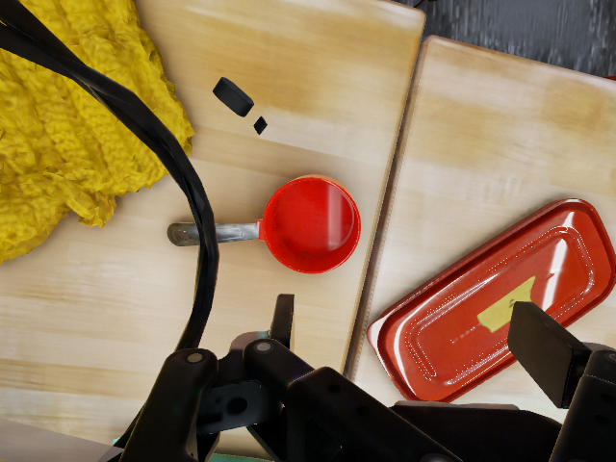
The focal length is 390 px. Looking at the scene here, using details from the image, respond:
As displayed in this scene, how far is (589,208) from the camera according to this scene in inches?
13.73

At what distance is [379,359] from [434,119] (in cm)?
21.5

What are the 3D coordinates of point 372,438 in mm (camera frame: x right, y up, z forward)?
(12, -39, 73)

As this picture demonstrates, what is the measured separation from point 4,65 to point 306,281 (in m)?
0.257

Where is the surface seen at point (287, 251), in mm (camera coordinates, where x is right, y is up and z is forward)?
(-17, -17, 312)

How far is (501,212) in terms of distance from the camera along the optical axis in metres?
0.349

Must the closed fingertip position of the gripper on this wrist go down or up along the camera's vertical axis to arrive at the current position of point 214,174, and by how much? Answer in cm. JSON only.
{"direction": "up", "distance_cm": 7.7}

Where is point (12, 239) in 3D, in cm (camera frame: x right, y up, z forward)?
(-19.3, -0.5, 25.3)

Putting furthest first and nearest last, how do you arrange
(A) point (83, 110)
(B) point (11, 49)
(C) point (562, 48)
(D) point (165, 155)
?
(C) point (562, 48)
(A) point (83, 110)
(D) point (165, 155)
(B) point (11, 49)

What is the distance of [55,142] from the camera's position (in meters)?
0.268

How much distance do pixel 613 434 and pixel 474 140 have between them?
295 millimetres

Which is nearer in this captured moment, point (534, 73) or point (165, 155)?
point (165, 155)

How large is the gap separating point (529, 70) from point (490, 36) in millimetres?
1173

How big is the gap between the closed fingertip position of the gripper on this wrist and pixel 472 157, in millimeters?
219

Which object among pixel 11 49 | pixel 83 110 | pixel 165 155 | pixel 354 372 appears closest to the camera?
pixel 11 49

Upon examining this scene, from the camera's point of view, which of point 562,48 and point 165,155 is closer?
point 165,155

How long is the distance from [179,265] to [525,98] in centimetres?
32.5

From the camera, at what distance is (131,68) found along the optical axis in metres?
0.258

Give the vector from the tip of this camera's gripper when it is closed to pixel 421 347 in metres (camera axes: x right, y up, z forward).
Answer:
(0.063, -0.073, 0.179)

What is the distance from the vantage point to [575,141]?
346mm

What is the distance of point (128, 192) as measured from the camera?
28.8 cm

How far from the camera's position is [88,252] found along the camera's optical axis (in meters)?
0.302

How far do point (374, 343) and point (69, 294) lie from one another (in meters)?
0.256

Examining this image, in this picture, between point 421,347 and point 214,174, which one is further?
point 421,347

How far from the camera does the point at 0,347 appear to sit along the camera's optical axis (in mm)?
305

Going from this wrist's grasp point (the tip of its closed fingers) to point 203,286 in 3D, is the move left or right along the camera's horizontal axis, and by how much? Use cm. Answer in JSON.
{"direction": "left", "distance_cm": 7.5}

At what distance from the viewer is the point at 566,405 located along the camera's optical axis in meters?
0.121
